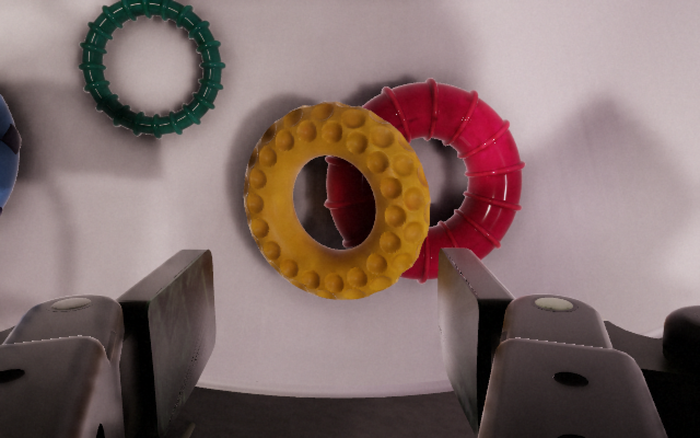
1. Is the thin green ring seen at column 127, row 119 more in the foreground than pixel column 667, row 275? (Y/N)
Y
2. If I'm looking through this camera, how far away is the thick orange-yellow ring seen at column 334, row 268? Spell it out.
twenty-three centimetres
3. How far back from the lens is pixel column 503, row 156? Spell it out.
twenty-four centimetres
4. Along the viewing direction, how far away is pixel column 199, row 108? Spell it out.
twenty-four centimetres
5. Where along the depth axis is pixel column 153, row 387, counting from the camera? Spell it out.
eight centimetres
6. please estimate depth for pixel column 140, row 197
Spell it out.
twenty-six centimetres
7. How far does the camera sit from pixel column 72, row 59? Spell it out.
twenty-four centimetres
